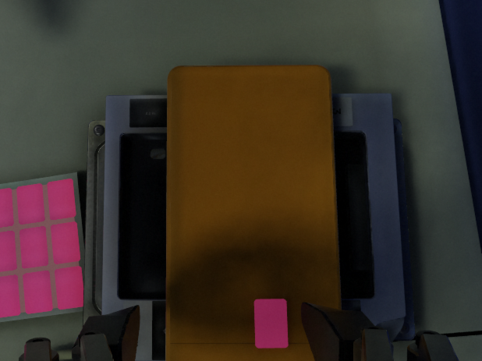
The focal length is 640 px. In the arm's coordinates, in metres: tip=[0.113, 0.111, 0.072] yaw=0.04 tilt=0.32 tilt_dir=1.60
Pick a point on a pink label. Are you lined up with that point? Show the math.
Pink label: pixel (274, 313)
Going straight down, the gripper lands at: (218, 313)
Error right in the image ≈ 0.022 m
Error up in the image ≈ -0.001 m
Image right, in the arm's axes = (cos(yaw), sin(yaw)) = (cos(0.04), sin(0.04)) = (0.999, 0.040)
Image up, in the arm's axes = (-sin(yaw), cos(yaw)) = (-0.040, 0.999)
Move = error right × image right + error up × image up = 0.022 × (0.999, 0.040) + (-0.001) × (-0.040, 0.999) = (0.022, 0.000) m
New position = tip + move = (0.113, 0.111) + (0.022, 0.000) = (0.135, 0.111) m
Length of the move = √(0.022² + 0.000²) = 0.022 m
Lined up (within 0.02 m)? 0.022 ≥ 0.02, so no
